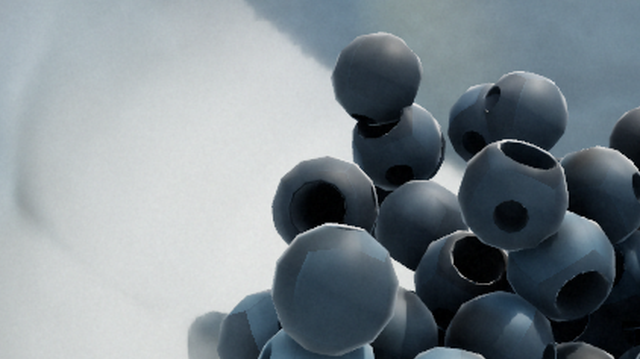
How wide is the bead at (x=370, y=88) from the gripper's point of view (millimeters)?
17 mm
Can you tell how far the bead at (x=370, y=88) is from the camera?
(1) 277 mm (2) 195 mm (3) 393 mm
2
